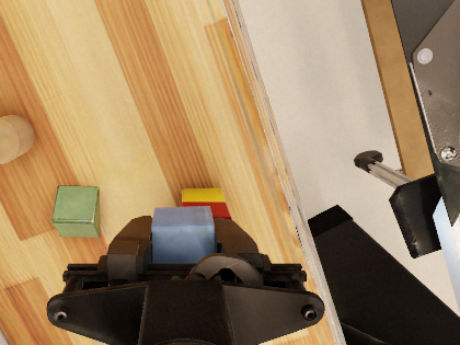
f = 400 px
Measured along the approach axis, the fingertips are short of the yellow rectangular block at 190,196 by 6.6 cm.
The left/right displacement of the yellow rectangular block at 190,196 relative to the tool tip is 0.5 cm to the right.
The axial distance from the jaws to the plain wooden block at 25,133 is 6.8 cm.
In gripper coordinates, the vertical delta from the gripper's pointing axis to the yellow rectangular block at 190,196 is 0.1 cm up.
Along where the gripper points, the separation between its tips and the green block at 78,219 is 6.4 cm.
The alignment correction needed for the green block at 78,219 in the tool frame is 7.2 cm to the left and 1.5 cm down.
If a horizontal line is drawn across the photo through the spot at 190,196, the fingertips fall below it.
